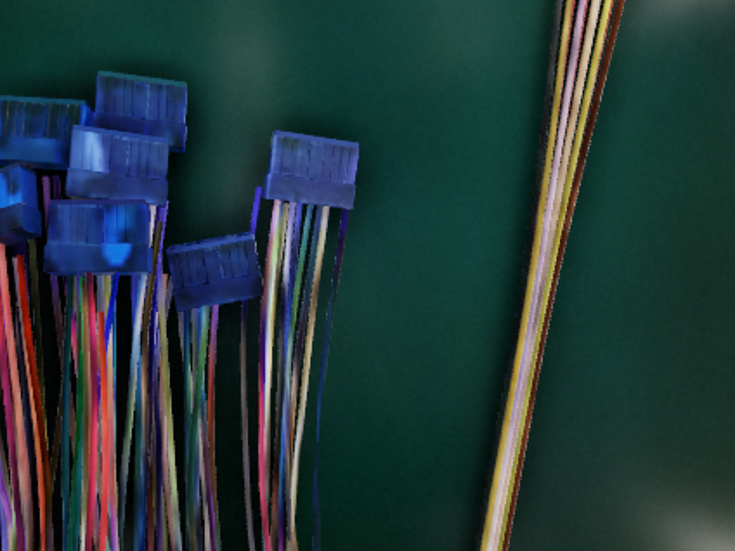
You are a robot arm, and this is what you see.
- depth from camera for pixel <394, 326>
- 12.0 centimeters
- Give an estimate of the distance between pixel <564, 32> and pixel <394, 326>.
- 8.3 centimeters
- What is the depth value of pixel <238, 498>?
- 11.1 centimeters
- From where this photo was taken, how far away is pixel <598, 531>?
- 13.2 centimeters
